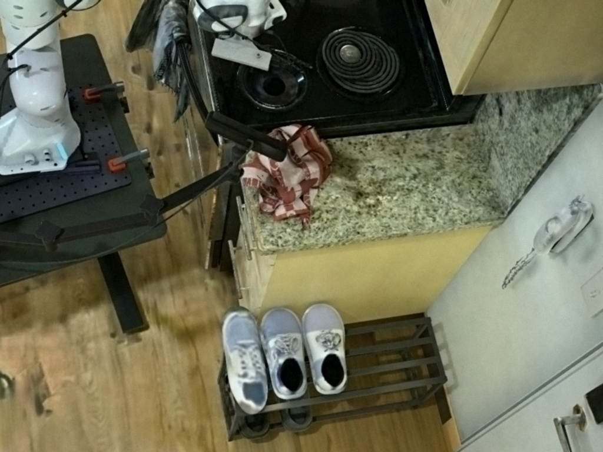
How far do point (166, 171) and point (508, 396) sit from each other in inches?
55.41

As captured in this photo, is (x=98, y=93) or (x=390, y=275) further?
(x=390, y=275)

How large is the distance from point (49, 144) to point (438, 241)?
1004mm

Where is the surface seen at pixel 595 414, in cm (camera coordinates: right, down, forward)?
(61.1, 39.2, 194.1)

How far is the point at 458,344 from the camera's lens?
2.75 metres

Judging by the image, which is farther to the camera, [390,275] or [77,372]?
[77,372]

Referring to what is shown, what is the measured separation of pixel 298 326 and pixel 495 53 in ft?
3.99

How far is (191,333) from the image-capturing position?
2.97 metres

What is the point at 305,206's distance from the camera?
221.3 centimetres

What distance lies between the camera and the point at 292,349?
255.0 centimetres

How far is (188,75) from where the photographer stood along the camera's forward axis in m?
2.36

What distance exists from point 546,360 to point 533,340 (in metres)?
0.07

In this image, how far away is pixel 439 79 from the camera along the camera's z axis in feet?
7.78

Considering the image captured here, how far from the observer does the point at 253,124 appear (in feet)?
7.41

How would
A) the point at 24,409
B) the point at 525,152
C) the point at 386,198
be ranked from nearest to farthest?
the point at 525,152 < the point at 386,198 < the point at 24,409

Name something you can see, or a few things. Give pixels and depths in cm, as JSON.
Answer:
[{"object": "trainer", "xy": [284, 366], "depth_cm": 256.8}, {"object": "grey towel", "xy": [171, 59], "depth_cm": 252.5}, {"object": "burner", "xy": [354, 56], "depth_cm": 235.6}, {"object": "shoe", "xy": [241, 341], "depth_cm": 258.7}]

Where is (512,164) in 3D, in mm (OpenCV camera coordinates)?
(504, -147, 2226)

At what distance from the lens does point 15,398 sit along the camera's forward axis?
280.2 cm
